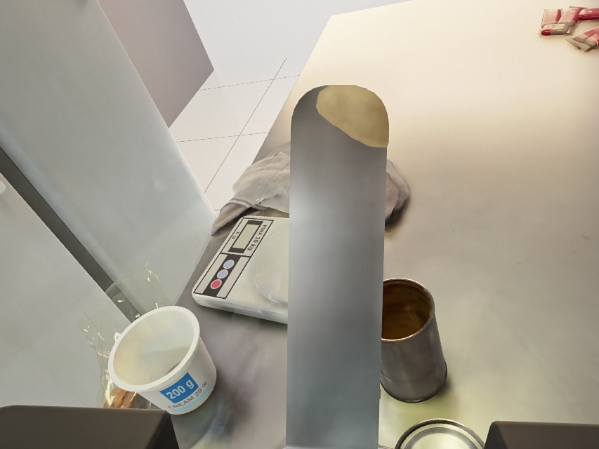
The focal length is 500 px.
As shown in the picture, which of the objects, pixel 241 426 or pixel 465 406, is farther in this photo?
pixel 241 426

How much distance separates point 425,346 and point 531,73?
23.08 inches

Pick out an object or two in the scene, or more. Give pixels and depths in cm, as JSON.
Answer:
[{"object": "small red packet", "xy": [588, 16], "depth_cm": 86.7}, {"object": "red handled offset spatula", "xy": [346, 138], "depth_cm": 14.3}, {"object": "empty white plastic tub", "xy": [173, 360], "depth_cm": 58.4}]

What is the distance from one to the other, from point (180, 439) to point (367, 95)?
47.9 centimetres

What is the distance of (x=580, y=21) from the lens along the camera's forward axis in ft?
2.888

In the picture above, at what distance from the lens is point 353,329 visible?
14.7cm

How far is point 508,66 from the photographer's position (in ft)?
2.771

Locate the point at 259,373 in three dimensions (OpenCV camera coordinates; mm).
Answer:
(-43, 162, 548)

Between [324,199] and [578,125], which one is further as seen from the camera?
[578,125]

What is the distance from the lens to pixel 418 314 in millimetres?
476

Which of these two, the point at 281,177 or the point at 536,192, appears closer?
the point at 536,192

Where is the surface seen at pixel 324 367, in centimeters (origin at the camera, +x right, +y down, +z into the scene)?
(0.7, 4.2, 14.8)

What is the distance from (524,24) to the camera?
3.053ft

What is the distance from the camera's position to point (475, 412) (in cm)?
44.8

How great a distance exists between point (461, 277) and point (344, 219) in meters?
0.452

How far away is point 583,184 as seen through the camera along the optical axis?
60.4 centimetres

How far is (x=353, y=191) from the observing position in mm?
144

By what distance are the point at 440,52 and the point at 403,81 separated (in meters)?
0.106
